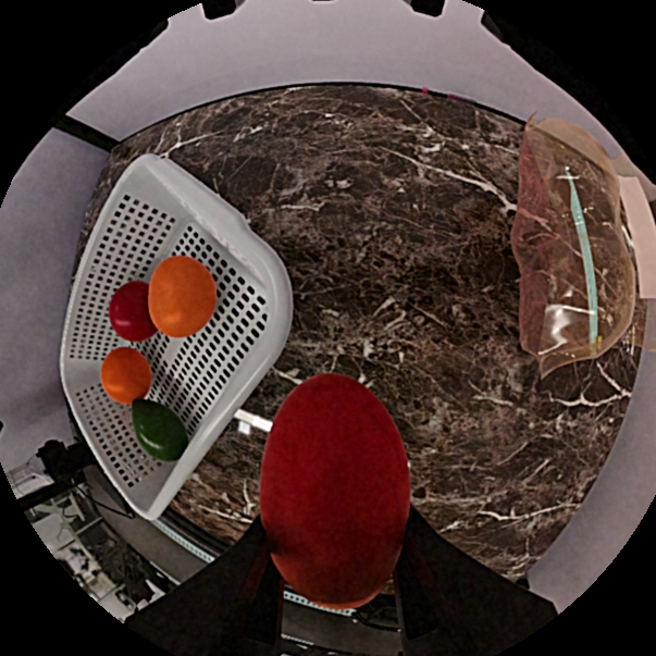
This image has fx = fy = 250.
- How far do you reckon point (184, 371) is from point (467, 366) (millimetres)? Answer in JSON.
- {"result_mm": 315}
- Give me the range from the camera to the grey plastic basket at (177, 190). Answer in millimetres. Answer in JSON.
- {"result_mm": 139}
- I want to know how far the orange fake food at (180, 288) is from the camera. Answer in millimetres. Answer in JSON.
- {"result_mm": 188}
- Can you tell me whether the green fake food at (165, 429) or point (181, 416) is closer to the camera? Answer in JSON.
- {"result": "green fake food at (165, 429)"}
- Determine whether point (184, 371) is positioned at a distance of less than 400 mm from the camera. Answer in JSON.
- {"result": true}
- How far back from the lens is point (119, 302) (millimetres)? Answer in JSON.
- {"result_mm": 196}
